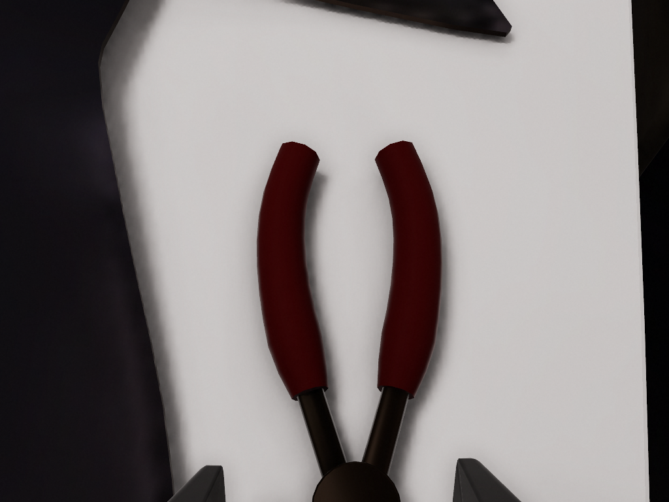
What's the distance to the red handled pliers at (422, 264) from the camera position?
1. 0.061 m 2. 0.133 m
2
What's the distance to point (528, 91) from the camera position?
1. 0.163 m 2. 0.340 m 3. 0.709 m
1
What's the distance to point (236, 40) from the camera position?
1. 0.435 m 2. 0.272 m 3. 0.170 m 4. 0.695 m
3
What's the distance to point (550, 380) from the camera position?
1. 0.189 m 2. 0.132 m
2
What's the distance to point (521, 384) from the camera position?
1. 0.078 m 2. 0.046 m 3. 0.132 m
3
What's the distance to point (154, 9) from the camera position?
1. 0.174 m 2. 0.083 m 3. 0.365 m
1
